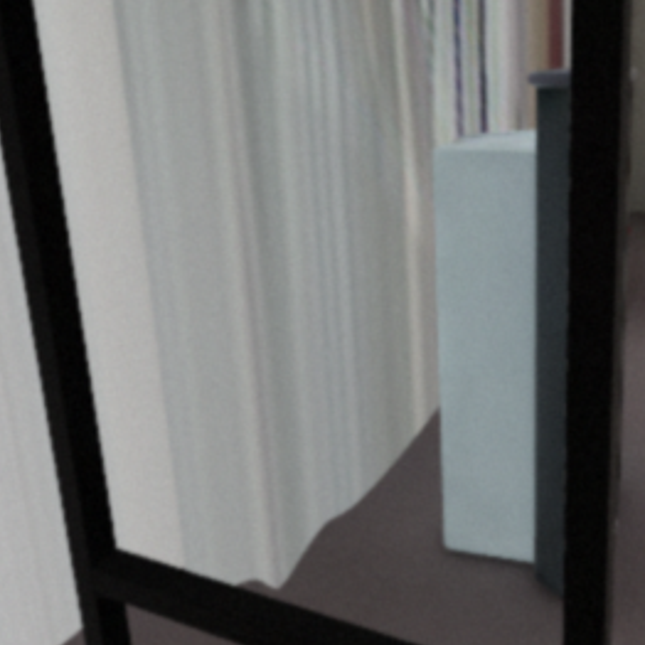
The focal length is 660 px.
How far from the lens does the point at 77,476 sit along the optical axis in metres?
0.615

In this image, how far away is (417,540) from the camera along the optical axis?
2.640 feet

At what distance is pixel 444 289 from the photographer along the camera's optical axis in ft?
2.187

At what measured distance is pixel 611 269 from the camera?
1.010ft

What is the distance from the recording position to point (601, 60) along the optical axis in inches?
10.75

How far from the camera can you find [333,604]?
743 mm

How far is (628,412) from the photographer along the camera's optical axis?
97.5 cm

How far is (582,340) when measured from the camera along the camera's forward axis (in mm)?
332

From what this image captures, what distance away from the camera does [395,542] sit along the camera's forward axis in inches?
31.79

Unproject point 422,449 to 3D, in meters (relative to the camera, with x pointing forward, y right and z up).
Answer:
(0.969, 0.159, -0.169)
